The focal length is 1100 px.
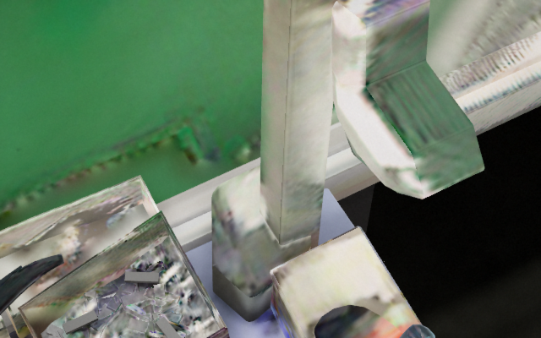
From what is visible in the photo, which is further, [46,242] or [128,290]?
[46,242]

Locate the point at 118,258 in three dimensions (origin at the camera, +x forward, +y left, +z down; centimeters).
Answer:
(86.9, 12.0, 7.0)

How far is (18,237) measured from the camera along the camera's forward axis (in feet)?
3.016

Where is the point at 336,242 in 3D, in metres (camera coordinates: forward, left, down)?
(0.889, -0.054, 0.060)

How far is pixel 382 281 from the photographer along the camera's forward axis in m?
0.870

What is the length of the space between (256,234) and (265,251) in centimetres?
1.7

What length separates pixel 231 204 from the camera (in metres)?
0.906

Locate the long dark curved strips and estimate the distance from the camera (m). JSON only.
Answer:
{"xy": [23, 277], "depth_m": 0.832}

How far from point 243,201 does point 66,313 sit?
171 mm

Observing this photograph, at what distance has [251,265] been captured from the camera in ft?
2.879

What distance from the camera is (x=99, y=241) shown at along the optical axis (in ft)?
3.093

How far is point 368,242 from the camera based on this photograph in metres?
0.891

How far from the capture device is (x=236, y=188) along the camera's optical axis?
916 mm

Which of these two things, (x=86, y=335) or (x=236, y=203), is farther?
(x=236, y=203)

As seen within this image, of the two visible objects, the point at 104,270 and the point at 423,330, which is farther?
the point at 104,270

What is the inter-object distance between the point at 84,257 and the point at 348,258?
22.6 centimetres

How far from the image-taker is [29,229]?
0.918 meters

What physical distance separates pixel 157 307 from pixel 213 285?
0.077 metres
